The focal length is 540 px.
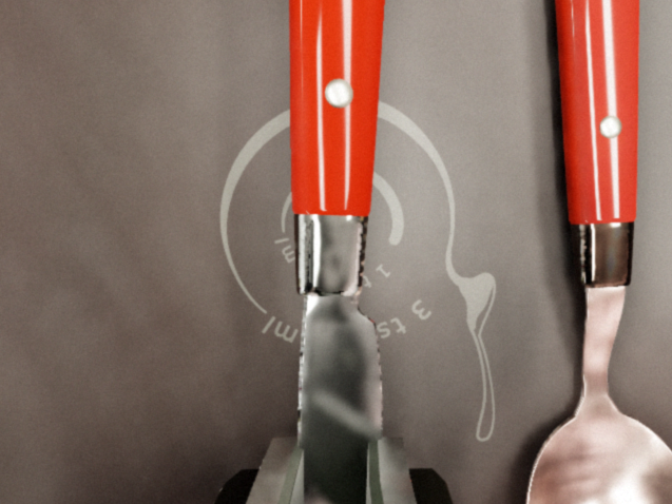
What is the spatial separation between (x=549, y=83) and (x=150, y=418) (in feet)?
0.409

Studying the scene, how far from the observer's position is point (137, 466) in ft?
0.439

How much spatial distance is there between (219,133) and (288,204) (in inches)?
0.90

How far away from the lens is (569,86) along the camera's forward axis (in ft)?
0.374

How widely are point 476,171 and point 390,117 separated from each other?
0.024 meters

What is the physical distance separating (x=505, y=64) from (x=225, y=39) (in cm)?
6.5

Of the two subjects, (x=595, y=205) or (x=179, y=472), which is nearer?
(x=595, y=205)

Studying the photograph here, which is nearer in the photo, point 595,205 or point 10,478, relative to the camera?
point 595,205

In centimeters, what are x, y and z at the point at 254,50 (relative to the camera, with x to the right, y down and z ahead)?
(-1.9, -4.7, 12.5)

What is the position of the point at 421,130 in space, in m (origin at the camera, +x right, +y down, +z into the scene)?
(0.020, -0.029, 0.125)

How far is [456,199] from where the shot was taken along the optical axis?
12.6cm

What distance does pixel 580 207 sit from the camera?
115 millimetres

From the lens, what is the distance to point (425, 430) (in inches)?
5.13

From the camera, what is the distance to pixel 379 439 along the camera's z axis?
102 mm

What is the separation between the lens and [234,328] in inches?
5.12

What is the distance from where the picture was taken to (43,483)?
13.5 centimetres

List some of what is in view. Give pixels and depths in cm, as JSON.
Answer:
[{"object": "knife", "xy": [346, 341], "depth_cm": 9.9}, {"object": "red handled utensil", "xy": [619, 491], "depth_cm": 12.7}]
